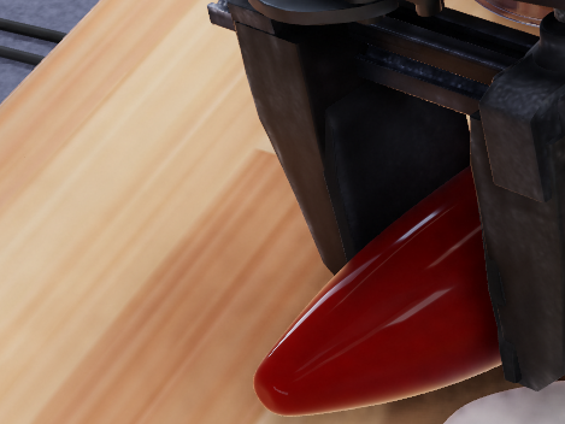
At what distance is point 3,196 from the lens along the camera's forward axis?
1.253 ft

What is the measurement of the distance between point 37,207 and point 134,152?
0.020m

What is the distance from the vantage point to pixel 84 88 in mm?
402

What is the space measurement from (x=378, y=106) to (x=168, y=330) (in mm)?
51

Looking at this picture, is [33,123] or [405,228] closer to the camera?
[405,228]

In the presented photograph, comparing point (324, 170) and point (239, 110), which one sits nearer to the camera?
point (324, 170)

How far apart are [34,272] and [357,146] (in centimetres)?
6.3

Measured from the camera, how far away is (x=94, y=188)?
0.382m

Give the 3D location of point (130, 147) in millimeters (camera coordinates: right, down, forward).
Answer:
(-26, -11, 390)

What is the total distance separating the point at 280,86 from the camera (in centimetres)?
33.2

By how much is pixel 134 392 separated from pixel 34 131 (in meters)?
0.066

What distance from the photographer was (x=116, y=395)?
1.137 feet

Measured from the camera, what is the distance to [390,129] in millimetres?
339

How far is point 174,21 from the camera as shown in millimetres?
415

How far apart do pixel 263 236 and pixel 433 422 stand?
4.9 cm

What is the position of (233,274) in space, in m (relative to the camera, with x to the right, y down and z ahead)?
(-0.008, 0.010, 0.365)

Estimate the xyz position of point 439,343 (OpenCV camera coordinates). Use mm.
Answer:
(22, 19, 326)

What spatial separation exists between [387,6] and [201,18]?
0.356 ft

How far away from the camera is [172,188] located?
381 millimetres

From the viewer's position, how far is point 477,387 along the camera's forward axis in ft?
1.127
